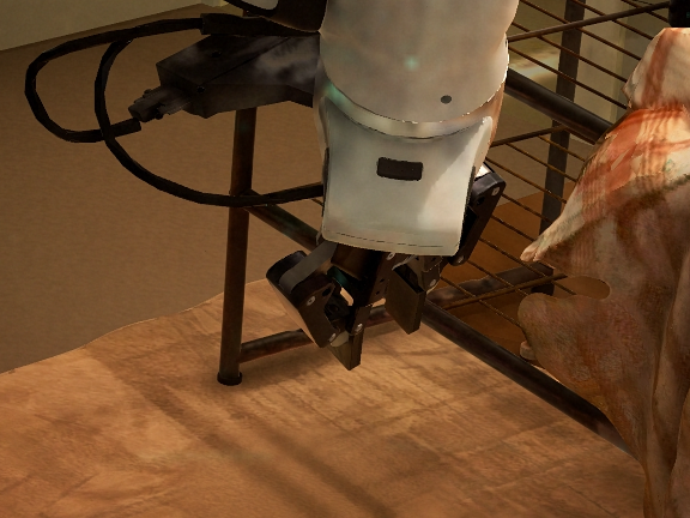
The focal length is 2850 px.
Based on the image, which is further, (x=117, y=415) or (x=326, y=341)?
(x=117, y=415)

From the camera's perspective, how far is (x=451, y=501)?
1.831 m

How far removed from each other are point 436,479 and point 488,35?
63.5 cm

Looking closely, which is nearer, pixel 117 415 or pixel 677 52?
pixel 677 52

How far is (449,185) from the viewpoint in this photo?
51.39 inches

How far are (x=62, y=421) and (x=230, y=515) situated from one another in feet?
0.517

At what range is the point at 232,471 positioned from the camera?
6.063 feet

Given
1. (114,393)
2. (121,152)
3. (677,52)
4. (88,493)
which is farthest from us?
(114,393)

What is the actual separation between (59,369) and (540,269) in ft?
1.249

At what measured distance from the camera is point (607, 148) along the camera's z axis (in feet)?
5.181

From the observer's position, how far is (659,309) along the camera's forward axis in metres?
1.560

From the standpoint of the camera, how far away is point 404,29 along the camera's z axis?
125.5 centimetres

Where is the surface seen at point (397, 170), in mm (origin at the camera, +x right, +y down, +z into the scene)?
(24, -40, 1304)

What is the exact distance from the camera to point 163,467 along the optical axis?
1.848 meters

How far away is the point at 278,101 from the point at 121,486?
50.6 centimetres

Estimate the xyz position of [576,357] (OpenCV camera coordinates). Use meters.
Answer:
(0.130, 0.055, 1.594)

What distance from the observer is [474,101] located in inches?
51.36
